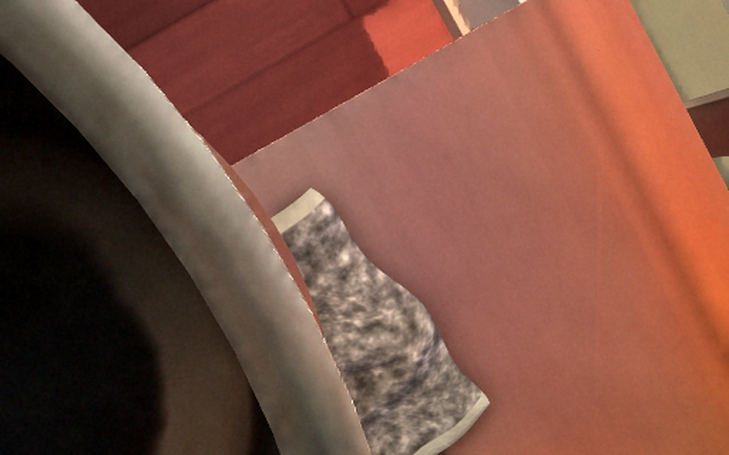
How far away does the spot at pixel 9,118 sit from the point where this was shot?
1) 298 millimeters
2) 201 millimeters
=> 2
please estimate depth for the spot at pixel 69,259
1) 210 millimeters
2) 363 millimeters
3) 1091 millimeters
4) 630 millimeters
=> 1
Which is at a greater distance from the camera, the spot at pixel 113,282 or the spot at pixel 352,255?
1) the spot at pixel 352,255
2) the spot at pixel 113,282
=> 1
